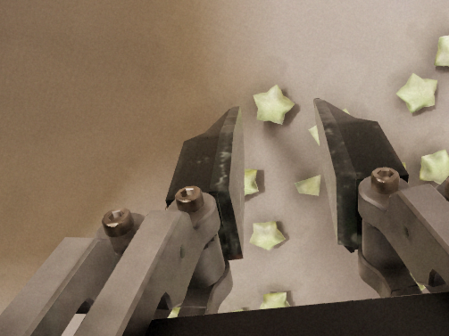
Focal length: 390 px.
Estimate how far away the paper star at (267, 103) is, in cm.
15.2
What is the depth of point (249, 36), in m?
0.146
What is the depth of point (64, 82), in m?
0.152
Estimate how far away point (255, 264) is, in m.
0.187
